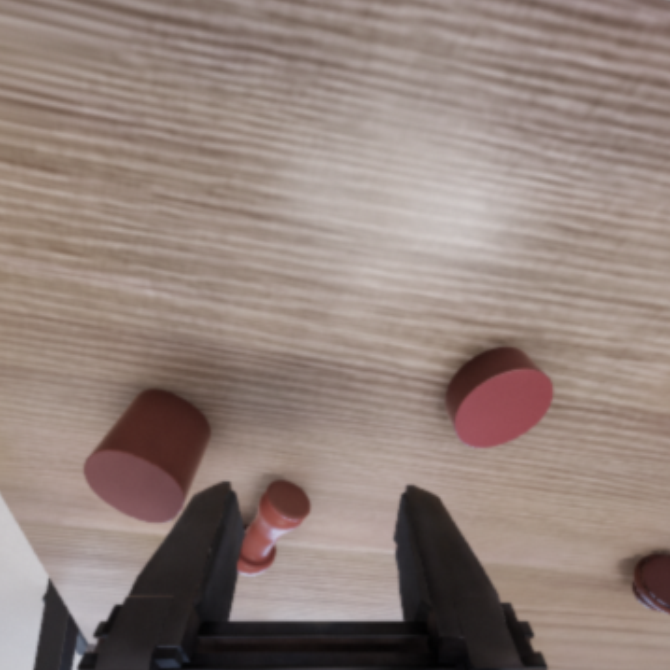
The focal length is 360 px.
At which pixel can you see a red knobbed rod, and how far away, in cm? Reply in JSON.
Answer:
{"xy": [282, 508], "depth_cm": 15.1}

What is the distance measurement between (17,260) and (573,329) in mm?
199

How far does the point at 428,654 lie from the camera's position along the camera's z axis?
6.1cm

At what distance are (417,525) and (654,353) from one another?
0.416ft

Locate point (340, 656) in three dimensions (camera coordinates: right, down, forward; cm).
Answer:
(0.1, 7.0, 6.0)

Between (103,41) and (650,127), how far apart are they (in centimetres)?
14.7

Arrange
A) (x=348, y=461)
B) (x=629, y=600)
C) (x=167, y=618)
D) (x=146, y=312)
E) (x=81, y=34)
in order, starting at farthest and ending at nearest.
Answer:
(x=629, y=600)
(x=348, y=461)
(x=146, y=312)
(x=81, y=34)
(x=167, y=618)

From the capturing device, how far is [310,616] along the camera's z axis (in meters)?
0.23

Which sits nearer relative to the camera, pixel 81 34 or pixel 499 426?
pixel 81 34

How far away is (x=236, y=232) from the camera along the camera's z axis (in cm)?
13.0

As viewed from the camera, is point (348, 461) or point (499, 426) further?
point (348, 461)

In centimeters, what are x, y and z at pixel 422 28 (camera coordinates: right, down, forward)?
(2.1, -6.8, 11.5)

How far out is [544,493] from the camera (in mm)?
176

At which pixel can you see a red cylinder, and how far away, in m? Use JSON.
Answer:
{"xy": [135, 480], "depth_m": 0.118}

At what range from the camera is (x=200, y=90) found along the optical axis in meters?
0.12

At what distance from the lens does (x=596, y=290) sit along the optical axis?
138mm

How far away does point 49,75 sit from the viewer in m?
0.12

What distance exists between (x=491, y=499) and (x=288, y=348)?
0.14 m

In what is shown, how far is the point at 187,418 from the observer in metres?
0.14
